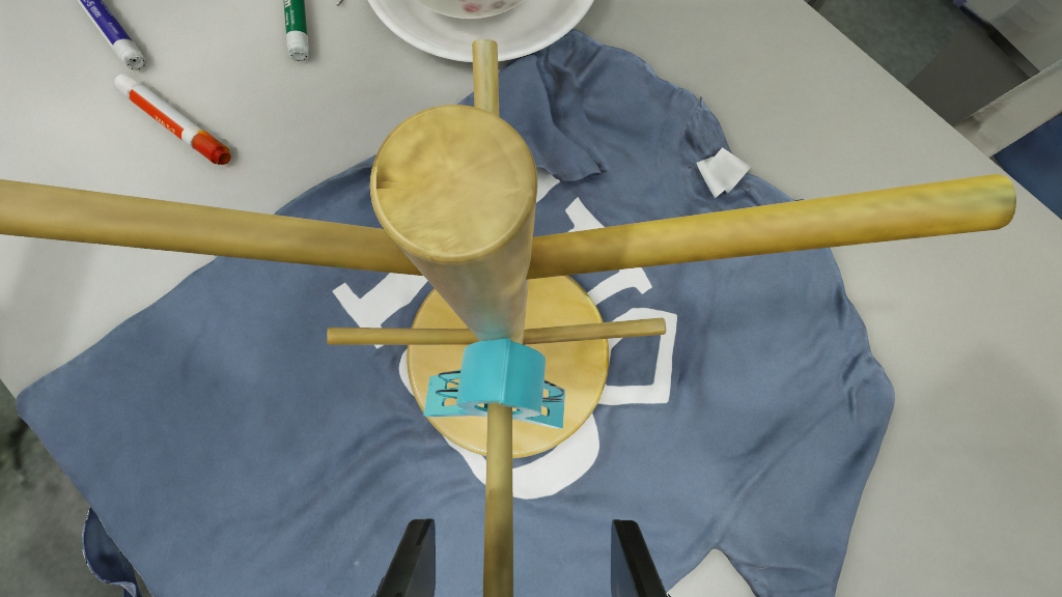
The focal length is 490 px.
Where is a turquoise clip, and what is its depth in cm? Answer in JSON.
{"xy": [490, 372], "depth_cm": 17.1}
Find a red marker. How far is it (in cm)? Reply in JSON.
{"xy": [166, 112], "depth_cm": 42.5}
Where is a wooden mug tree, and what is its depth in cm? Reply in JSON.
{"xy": [485, 190], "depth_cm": 6.6}
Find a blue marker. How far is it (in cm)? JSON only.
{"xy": [117, 40], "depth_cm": 43.8}
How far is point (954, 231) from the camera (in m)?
0.08
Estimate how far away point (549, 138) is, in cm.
42.8
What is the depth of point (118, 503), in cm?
38.0
